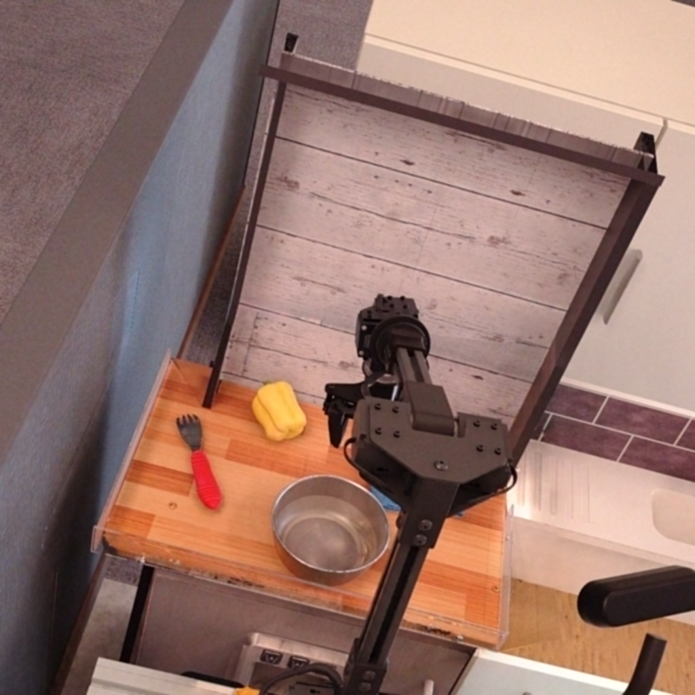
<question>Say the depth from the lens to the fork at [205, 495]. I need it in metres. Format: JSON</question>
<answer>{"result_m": 1.1}</answer>
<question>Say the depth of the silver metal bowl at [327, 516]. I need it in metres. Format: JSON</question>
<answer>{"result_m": 1.2}</answer>
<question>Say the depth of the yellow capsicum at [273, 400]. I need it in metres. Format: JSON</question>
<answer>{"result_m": 1.2}</answer>
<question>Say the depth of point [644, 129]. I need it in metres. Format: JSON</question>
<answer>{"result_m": 1.6}</answer>
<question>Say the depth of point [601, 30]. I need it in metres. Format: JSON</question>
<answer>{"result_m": 1.8}</answer>
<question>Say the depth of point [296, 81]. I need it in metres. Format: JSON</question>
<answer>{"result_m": 1.0}</answer>
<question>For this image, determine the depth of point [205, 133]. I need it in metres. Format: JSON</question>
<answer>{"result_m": 1.6}</answer>
